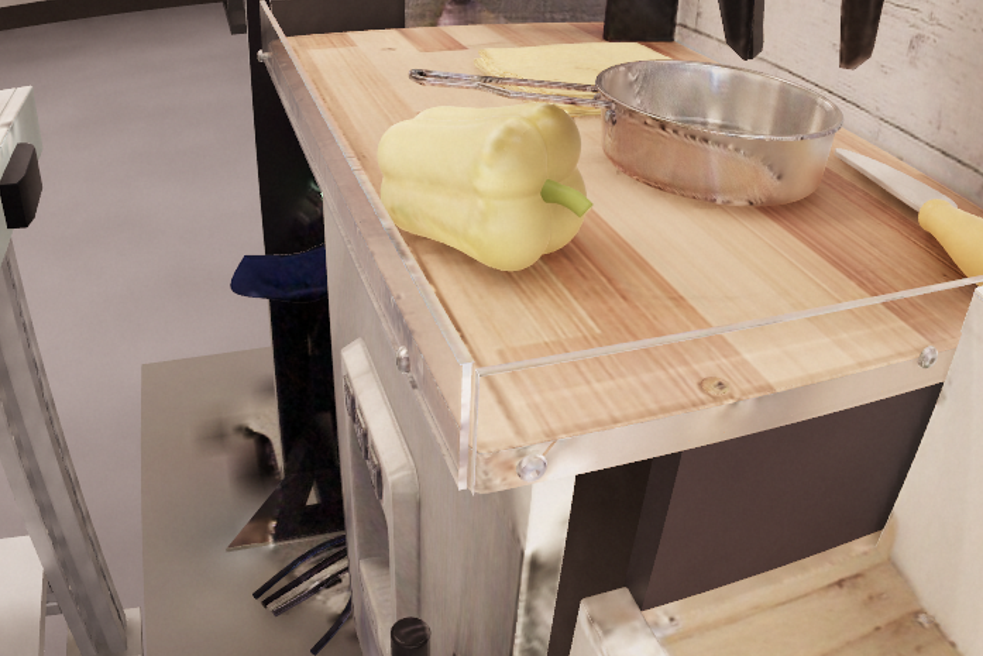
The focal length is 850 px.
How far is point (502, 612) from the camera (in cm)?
25.0
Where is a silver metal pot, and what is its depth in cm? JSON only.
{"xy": [684, 147], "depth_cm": 28.7}
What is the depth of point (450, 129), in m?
0.24
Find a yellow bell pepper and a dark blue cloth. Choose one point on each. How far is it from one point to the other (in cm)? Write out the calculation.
Yellow bell pepper: at (502, 186), depth ≈ 22.7 cm
Dark blue cloth: at (295, 270), depth ≈ 78.4 cm
Difference in the image plane ≈ 15.0 cm
Depth difference = 78.4 - 22.7 = 55.7 cm
Total distance = √(difference in the image plane² + depth difference²) = √(15.0² + 55.7²) = 57.7 cm
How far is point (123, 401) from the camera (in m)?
1.05
